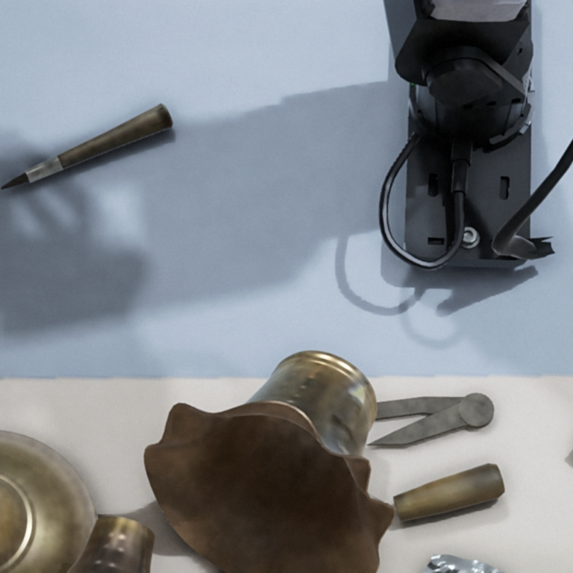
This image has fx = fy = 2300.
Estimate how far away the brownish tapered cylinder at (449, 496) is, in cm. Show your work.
Physical span ≈ 1.8 cm
Edge pixels: (443, 477), (454, 510)
Apparent span = sqrt((454 - 443)^2 + (510 - 477)^2) = 35 px
Distance = focal length * physical span / apparent span = 2300 * 1.8 / 35 = 118.3 cm
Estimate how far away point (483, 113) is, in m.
1.259
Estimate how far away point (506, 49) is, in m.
1.202
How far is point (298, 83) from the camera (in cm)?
134.3
